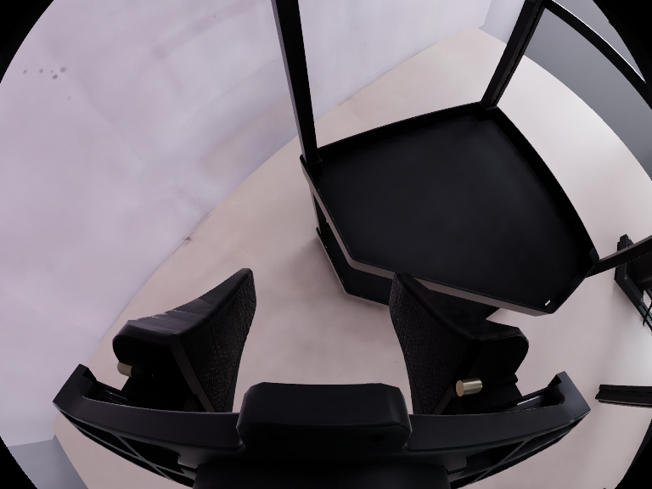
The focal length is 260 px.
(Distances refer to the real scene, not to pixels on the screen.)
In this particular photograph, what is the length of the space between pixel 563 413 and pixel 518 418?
2.5 centimetres

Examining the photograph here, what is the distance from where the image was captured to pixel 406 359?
0.098 meters

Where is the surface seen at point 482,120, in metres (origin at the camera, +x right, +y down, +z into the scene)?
(0.171, -0.136, 0.227)

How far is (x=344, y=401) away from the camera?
0.026m

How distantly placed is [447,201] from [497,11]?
51.74 inches

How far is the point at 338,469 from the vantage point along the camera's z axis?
0.091 ft

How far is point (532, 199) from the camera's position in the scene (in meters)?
0.196

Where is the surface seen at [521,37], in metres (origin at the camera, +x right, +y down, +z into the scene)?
(0.164, -0.174, 0.124)

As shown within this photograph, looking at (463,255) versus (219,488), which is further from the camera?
(463,255)

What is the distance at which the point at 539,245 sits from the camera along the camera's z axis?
0.594 ft

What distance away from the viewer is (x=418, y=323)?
0.289 ft

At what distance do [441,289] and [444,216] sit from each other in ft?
0.203

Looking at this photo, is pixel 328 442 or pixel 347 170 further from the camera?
pixel 347 170

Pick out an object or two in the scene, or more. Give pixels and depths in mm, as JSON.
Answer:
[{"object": "black rack", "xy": [477, 235], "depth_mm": 188}]

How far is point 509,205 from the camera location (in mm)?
195

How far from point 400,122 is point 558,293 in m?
0.212

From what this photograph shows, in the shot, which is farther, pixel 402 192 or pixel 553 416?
pixel 402 192

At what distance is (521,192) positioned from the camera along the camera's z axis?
0.653ft
